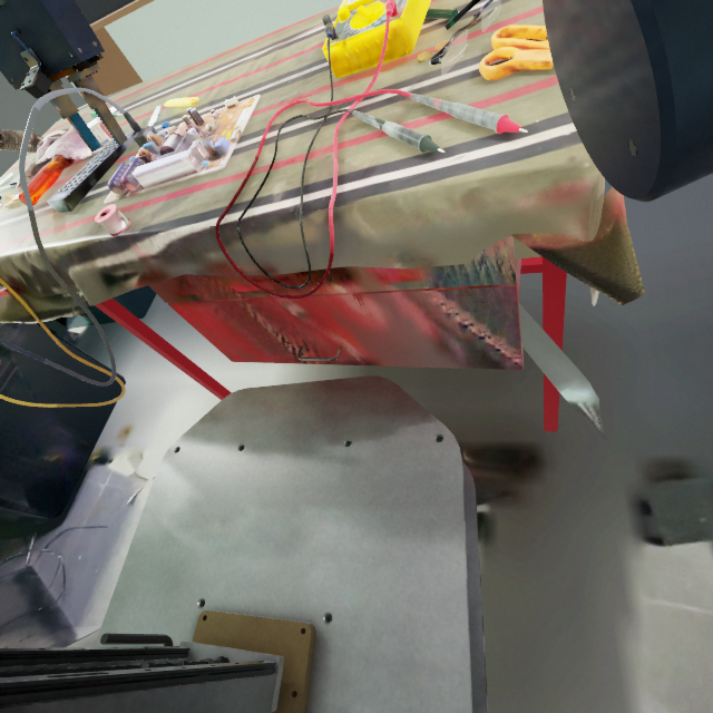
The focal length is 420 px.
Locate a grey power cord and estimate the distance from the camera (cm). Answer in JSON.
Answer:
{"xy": [137, 126], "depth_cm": 58.2}

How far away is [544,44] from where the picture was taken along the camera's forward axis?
0.357 meters

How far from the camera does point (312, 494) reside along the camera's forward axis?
0.611m

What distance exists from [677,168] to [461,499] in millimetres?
495

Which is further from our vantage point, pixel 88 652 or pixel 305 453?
pixel 305 453

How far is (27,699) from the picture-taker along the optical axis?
236mm

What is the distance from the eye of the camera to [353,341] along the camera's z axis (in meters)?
0.525

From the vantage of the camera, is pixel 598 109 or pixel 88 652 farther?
pixel 88 652

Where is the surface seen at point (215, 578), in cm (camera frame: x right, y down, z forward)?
(-20.2, 31.8, 59.4)

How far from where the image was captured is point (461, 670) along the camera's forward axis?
441mm

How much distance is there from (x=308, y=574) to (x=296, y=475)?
0.140 metres

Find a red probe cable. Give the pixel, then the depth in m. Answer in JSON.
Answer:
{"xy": [251, 169], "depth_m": 0.441}

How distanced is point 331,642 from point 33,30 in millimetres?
820

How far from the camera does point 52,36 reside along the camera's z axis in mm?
498

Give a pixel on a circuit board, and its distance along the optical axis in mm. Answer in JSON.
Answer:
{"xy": [166, 147], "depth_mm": 518}

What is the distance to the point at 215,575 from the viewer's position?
597mm

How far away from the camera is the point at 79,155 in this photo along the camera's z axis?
67.8 centimetres

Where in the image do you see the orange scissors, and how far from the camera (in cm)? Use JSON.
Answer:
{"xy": [521, 59], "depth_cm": 35.7}

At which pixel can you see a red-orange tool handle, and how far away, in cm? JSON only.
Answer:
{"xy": [36, 192], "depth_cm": 63.1}

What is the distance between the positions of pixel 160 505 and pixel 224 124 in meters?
0.596

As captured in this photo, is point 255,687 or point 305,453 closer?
point 255,687

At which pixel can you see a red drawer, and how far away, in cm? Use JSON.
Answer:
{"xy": [474, 313], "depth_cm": 42.0}

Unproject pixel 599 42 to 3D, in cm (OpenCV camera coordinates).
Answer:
(5.9, -7.6, 10.1)
